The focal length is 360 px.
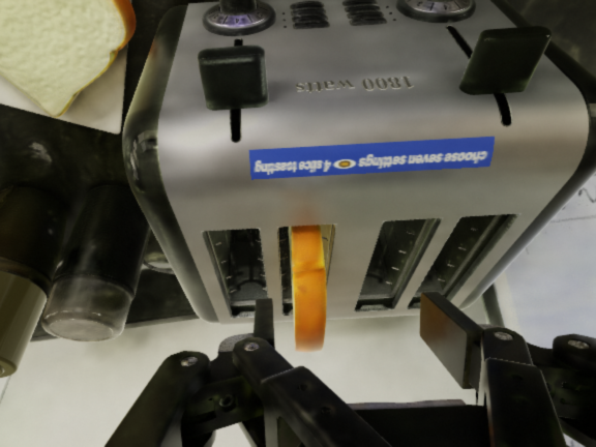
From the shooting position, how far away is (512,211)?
0.755ft

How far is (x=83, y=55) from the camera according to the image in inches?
10.87

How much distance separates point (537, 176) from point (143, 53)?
31.7 centimetres

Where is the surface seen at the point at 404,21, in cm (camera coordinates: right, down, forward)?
(7.1, -13.8, 25.2)

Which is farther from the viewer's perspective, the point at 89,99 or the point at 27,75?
the point at 89,99

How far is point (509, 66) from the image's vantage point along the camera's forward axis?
0.616 feet

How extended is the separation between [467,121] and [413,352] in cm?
32.9

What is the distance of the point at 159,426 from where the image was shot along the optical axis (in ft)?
0.256

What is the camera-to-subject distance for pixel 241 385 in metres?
0.106

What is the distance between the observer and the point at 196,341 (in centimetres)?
50.3

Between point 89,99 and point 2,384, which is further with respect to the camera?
point 2,384

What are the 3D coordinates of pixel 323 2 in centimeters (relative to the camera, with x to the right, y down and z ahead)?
(1.8, -16.6, 27.2)

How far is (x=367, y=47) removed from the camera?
0.230 metres

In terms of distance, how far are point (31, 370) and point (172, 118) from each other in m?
0.560

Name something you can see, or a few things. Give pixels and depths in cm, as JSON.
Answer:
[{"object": "dark brown container", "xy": [11, 220], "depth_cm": 38.3}, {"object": "translucent grey cap", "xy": [98, 303], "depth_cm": 35.0}, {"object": "slim black cylinder", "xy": [107, 233], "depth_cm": 39.3}]

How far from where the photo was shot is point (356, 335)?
0.467 metres

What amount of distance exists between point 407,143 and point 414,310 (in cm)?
20.3

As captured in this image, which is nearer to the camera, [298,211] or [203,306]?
[298,211]
